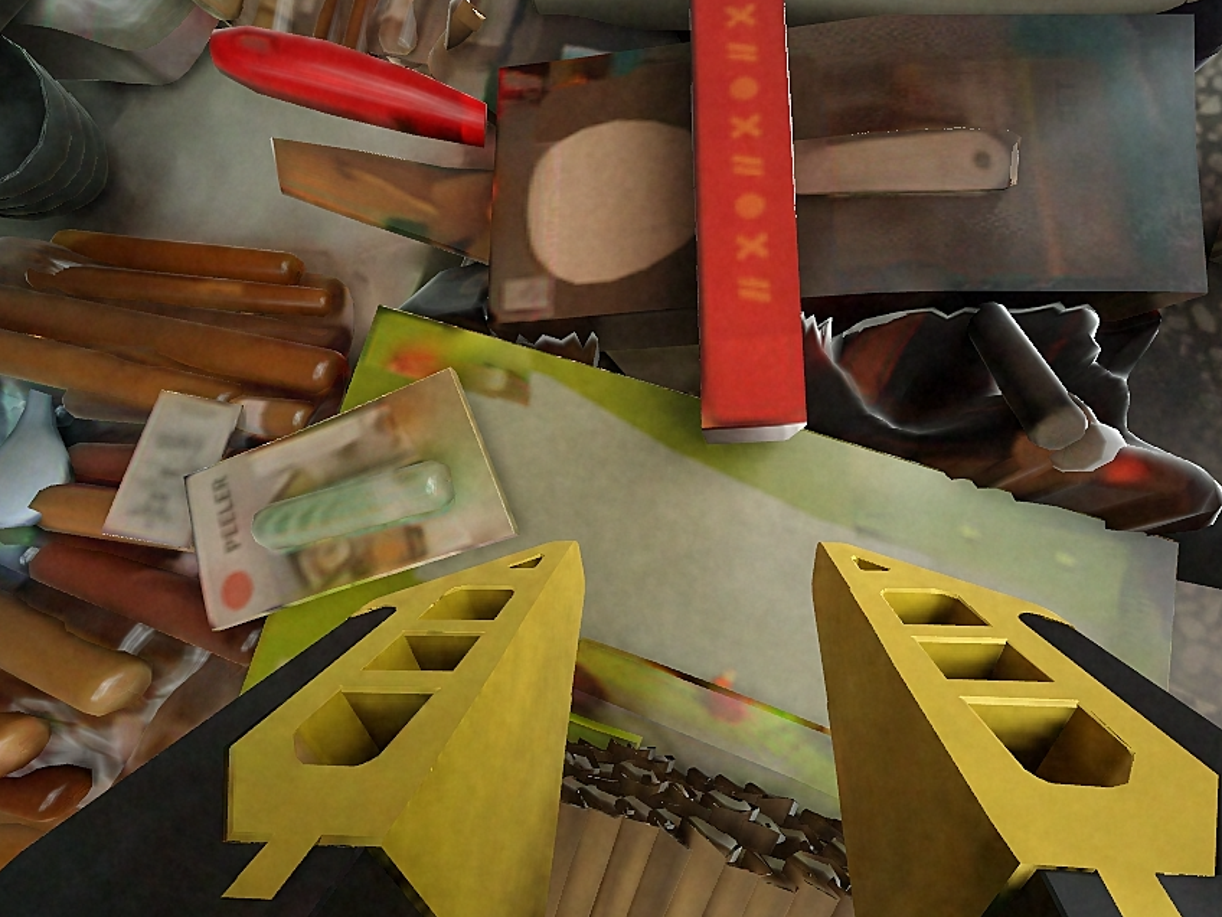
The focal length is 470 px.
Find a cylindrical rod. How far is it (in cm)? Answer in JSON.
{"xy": [1025, 379], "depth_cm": 15.4}
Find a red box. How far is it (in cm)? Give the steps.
Position in the image: (724, 97)
Opposite edges: (693, 161), (792, 156)
Apparent span = √((792 - 693)² + (161 - 156)²) = 99 px
Real span ≈ 2.9 cm
Depth = focal length · real span / apparent span = 470 · 2.9 / 99 = 13.8 cm
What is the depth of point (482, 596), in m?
0.075
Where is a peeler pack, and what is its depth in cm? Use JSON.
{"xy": [398, 489], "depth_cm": 17.8}
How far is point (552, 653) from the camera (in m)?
0.077
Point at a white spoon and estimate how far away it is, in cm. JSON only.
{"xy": [2, 485], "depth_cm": 21.9}
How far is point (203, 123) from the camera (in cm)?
30.0
